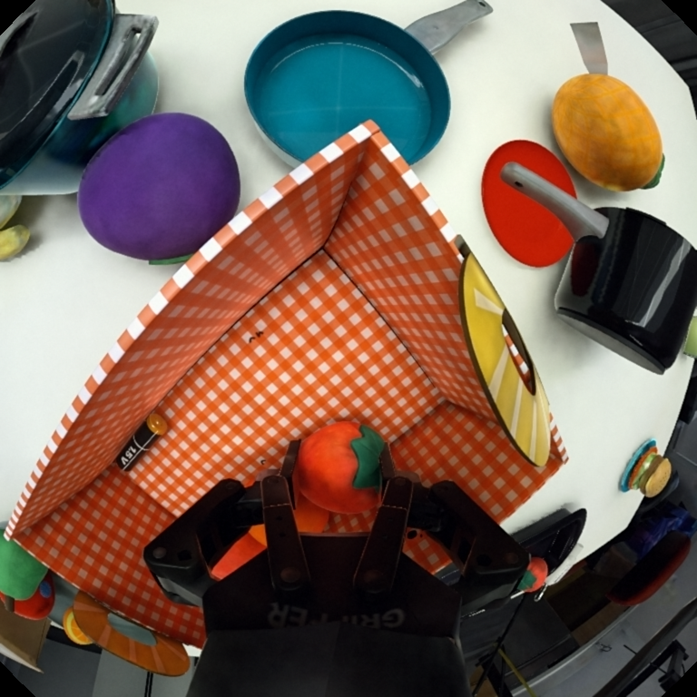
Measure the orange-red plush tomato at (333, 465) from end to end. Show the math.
Actual size: about 4.2 cm
Opposite edges: (298, 462), (379, 470)
Size in the image = sqrt((379 - 298)^2 + (470 - 462)^2) = 81 px
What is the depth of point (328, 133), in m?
0.16
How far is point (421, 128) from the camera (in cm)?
16.4
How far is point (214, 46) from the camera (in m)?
0.12
